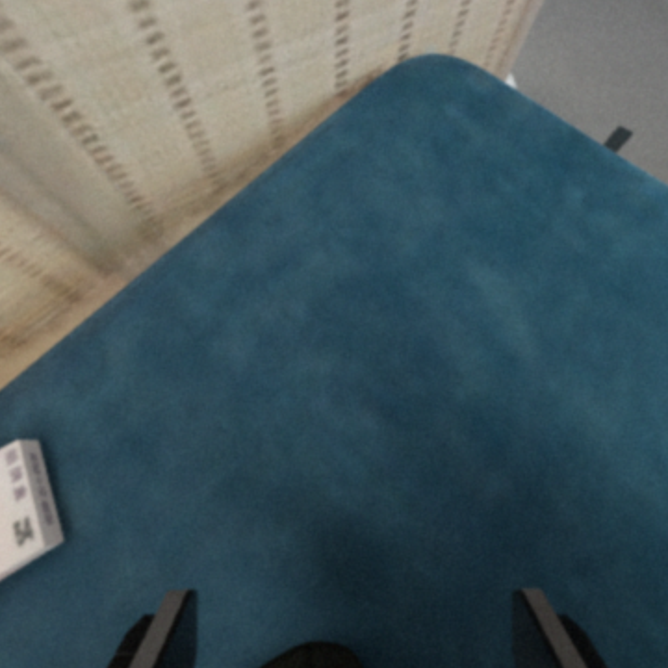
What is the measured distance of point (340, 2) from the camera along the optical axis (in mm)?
266

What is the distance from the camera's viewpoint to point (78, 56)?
8.61 inches

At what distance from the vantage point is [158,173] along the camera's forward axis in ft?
1.091

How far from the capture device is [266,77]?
295 mm

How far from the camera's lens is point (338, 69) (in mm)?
325

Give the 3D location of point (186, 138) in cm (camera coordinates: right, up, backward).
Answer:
(-11.5, 15.5, -31.3)

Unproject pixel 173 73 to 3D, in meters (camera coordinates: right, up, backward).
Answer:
(-0.107, 0.174, -0.256)

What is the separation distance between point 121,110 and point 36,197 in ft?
0.284

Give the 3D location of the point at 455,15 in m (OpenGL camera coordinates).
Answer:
(0.113, 0.296, -0.344)

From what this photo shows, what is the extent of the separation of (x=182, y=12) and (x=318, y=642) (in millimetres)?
332

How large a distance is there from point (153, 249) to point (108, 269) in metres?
0.043

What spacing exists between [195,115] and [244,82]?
4.4 cm

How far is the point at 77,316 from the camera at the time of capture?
43.9 cm

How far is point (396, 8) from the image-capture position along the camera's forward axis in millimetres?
298

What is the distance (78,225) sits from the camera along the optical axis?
33.4 centimetres

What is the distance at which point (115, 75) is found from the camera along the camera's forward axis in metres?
0.239

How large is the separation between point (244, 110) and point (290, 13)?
0.272 feet
